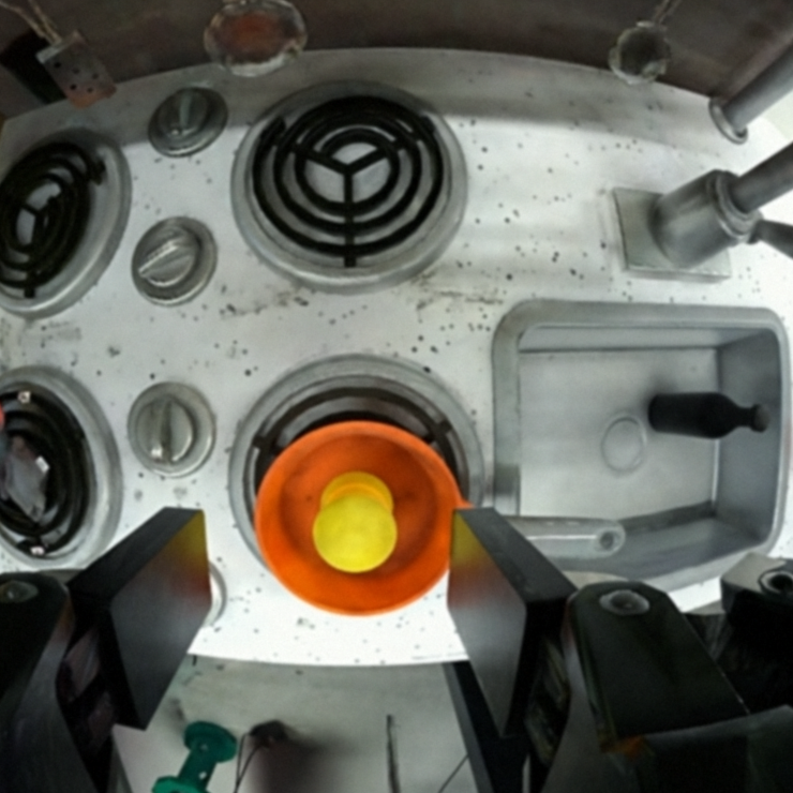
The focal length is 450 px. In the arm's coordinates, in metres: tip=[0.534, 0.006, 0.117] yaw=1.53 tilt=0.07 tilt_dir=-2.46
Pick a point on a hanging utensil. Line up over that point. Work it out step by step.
Hanging utensil: pixel (241, 38)
Where the gripper would land: (350, 458)
Gap right in the picture: about -0.050 m
Gap up in the picture: about 0.195 m
Picture right, in the arm's axes = (cos(yaw), sin(yaw)) = (cos(1.53), sin(1.53)) = (0.041, 0.999)
Picture up, in the arm's axes = (-sin(yaw), cos(yaw)) = (-0.999, 0.041)
Move = gap right * picture right + gap up * picture up = -0.050 * (0.041, 0.999) + 0.195 * (-0.999, 0.041) = (-0.197, -0.042) m
Target = tip + move = (0.534, 0.006) + (-0.197, -0.042) = (0.337, -0.036) m
Length of the move = sqrt((-0.197)^2 + (-0.042)^2) = 0.201 m
Already lined up (within 0.02 m)? 0.201 >= 0.02, so no
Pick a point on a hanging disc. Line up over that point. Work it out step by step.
Hanging disc: pixel (641, 55)
Where the gripper would land: (350, 458)
Gap right in the picture: about 0.156 m
Gap up in the picture: about 0.204 m
Picture right, in the arm's axes = (cos(yaw), sin(yaw)) = (cos(1.53), sin(1.53)) = (0.041, 0.999)
Picture up, in the arm's axes = (-sin(yaw), cos(yaw)) = (-0.999, 0.041)
Move = gap right * picture right + gap up * picture up = 0.156 * (0.041, 0.999) + 0.204 * (-0.999, 0.041) = (-0.197, 0.164) m
Target = tip + move = (0.534, 0.006) + (-0.197, 0.164) = (0.337, 0.170) m
Length of the move = sqrt((-0.197)^2 + 0.164^2) = 0.256 m
Already lined up (within 0.02 m)? 0.256 >= 0.02, so no
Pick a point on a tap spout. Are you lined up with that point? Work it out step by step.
Tap spout: pixel (787, 175)
Where the gripper would land: (350, 458)
Gap right in the picture: about 0.190 m
Gap up in the picture: about 0.118 m
Picture right, in the arm's axes = (cos(yaw), sin(yaw)) = (cos(1.53), sin(1.53)) = (0.041, 0.999)
Picture up, in the arm's axes = (-sin(yaw), cos(yaw)) = (-0.999, 0.041)
Move = gap right * picture right + gap up * picture up = 0.190 * (0.041, 0.999) + 0.118 * (-0.999, 0.041) = (-0.110, 0.195) m
Target = tip + move = (0.534, 0.006) + (-0.110, 0.195) = (0.424, 0.201) m
Length of the move = sqrt((-0.110)^2 + 0.195^2) = 0.224 m
Lined up (within 0.02 m)? 0.224 >= 0.02, so no
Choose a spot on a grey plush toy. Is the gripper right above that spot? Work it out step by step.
Grey plush toy: pixel (4, 458)
Where the gripper would land: (350, 458)
Gap right in the picture: about -0.200 m
Gap up in the picture: about -0.012 m
Picture right, in the arm's axes = (cos(yaw), sin(yaw)) = (cos(1.53), sin(1.53)) = (0.041, 0.999)
Picture up, in the arm's axes = (-sin(yaw), cos(yaw)) = (-0.999, 0.041)
Move = gap right * picture right + gap up * picture up = -0.200 * (0.041, 0.999) + (-0.012) * (-0.999, 0.041) = (0.004, -0.200) m
Target = tip + move = (0.534, 0.006) + (0.004, -0.200) = (0.538, -0.194) m
Length of the move = sqrt(0.004^2 + (-0.200)^2) = 0.200 m
Lined up (within 0.02 m)? 0.200 >= 0.02, so no
